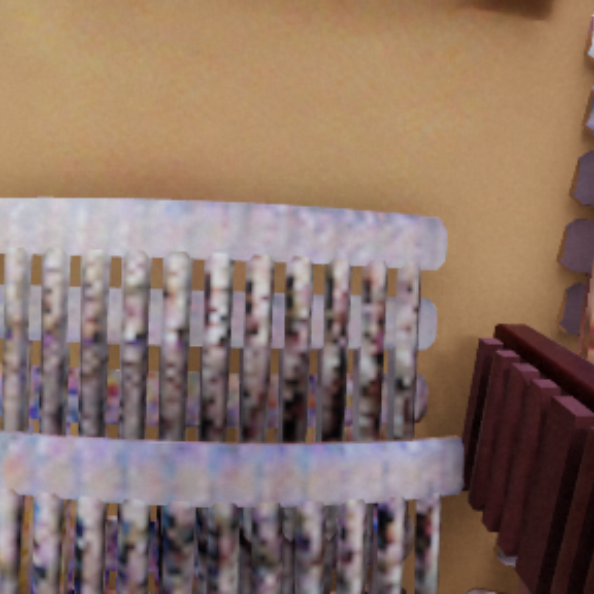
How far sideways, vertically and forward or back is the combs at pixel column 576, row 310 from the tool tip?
5.2 cm to the right, then 0.8 cm up, then 1.1 cm forward.

